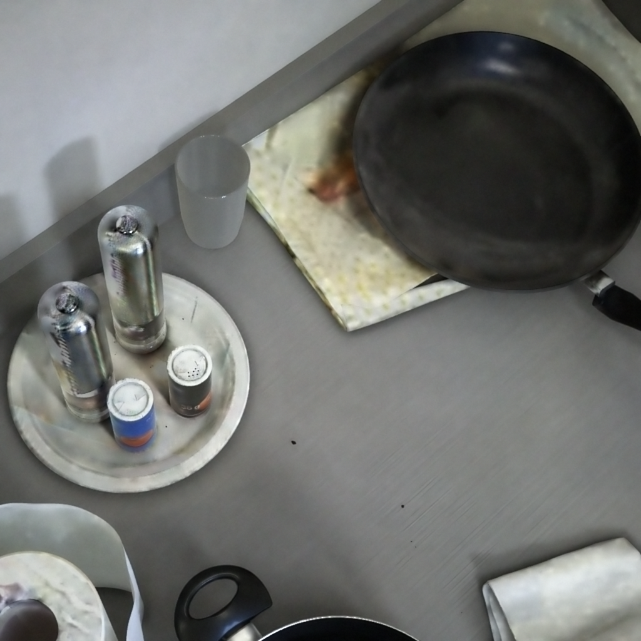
1. How far apart, point to point, are the translucent cup located at column 205, row 168 and the blue salt shaker located at column 136, row 404?
Roughly 268 millimetres
2. Estimate the distance between the camera and the spot at pixel column 27, row 206.
Roughly 1011 millimetres
3. What's the distance between the spot at pixel column 563, row 606 and the black frying pan located at column 466, row 112?
Roughly 544 millimetres
4. how far away is the black pepper shaker located at column 193, row 391 from the camera in this shot
Roughly 1036 millimetres
5. If I'm looking through this camera, how far away is the translucent cup located at column 205, row 168?
Roughly 1146 millimetres
6. the depth at the blue salt shaker located at column 136, row 404?
Roughly 1010 millimetres
7. Report the point-to-point distance between the black pepper shaker located at column 193, row 391 and the spot at pixel column 12, row 457.
Roughly 189 millimetres
8. So how far away from us is the black frying pan located at column 466, row 112 in this picture?
Roughly 1269 millimetres
